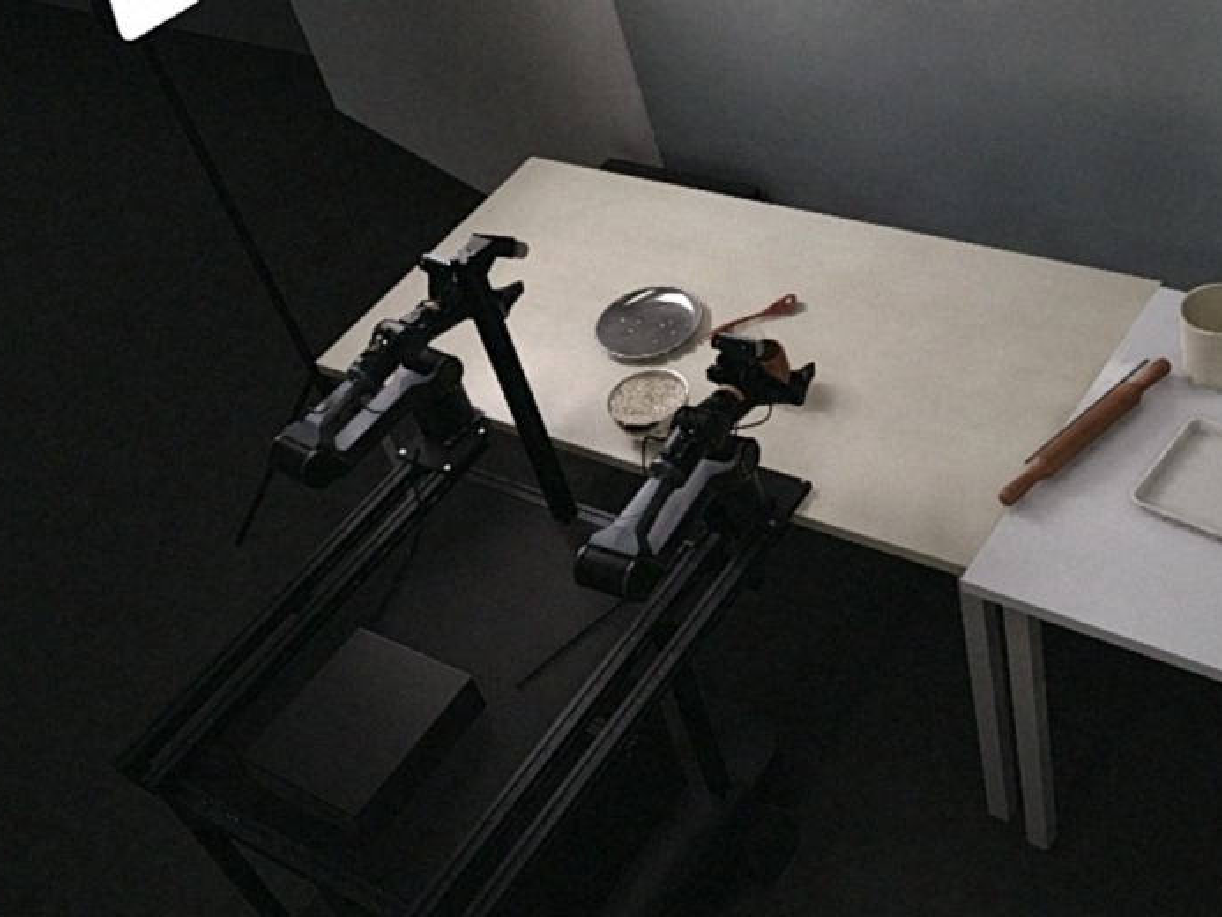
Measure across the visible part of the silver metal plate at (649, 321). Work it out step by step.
Real span ~ 19.8 cm
Edge pixels: (596, 339), (701, 304)
Span in pixels = sqrt((701 - 596)**2 + (339 - 304)**2) = 111 px
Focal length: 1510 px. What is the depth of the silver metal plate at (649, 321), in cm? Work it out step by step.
Distance from the camera = focal length * real span / span in pixels = 1510 * 19.8 / 111 = 269.4 cm
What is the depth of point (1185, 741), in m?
2.776
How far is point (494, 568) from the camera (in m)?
2.397
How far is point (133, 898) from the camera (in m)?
2.988
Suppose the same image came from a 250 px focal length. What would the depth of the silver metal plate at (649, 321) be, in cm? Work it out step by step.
Distance from the camera = focal length * real span / span in pixels = 250 * 19.8 / 111 = 44.6 cm
